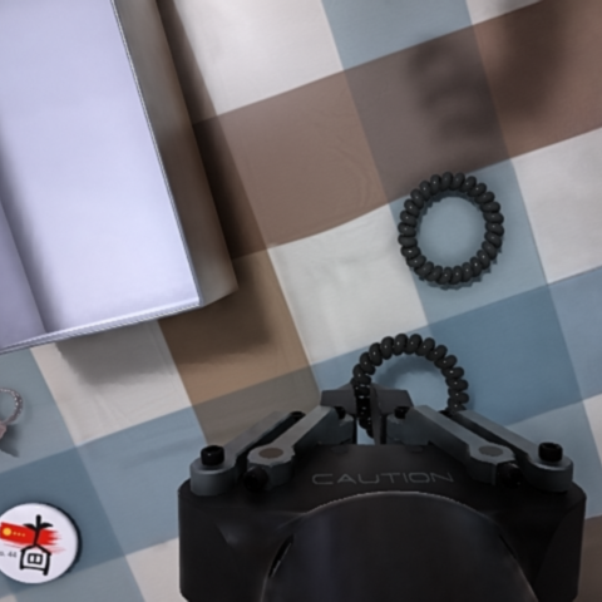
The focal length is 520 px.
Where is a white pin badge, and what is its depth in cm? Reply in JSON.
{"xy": [19, 547], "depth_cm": 27.0}
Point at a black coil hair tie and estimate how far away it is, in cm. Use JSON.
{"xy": [400, 339], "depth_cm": 22.3}
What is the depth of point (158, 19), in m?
0.238
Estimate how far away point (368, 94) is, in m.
0.251
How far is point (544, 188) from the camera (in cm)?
25.9
